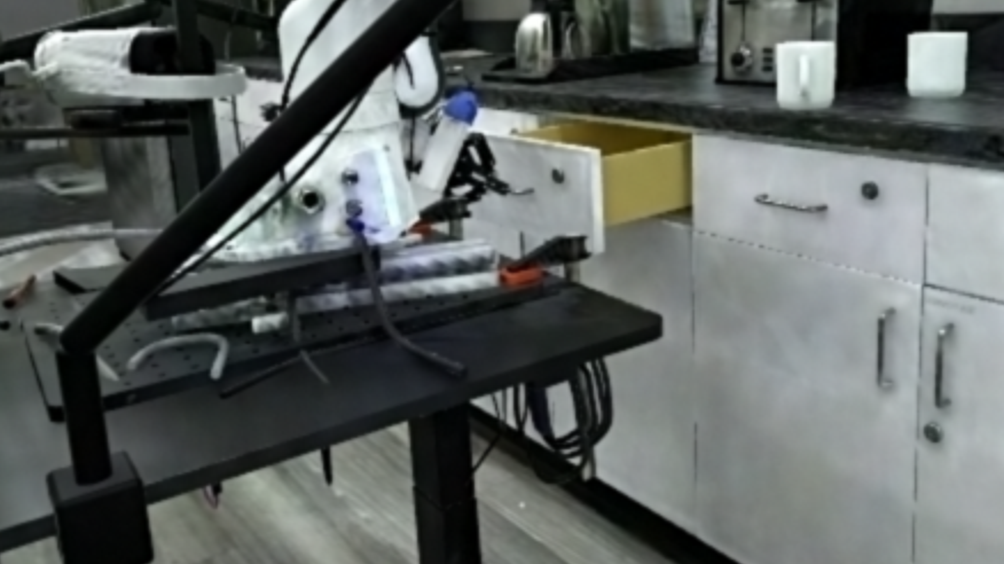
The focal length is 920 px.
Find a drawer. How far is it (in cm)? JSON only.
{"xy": [849, 212], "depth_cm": 123.7}
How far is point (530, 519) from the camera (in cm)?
187.5
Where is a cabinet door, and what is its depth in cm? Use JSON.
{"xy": [785, 409], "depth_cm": 138.5}
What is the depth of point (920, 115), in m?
1.170
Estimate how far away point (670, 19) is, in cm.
198.4
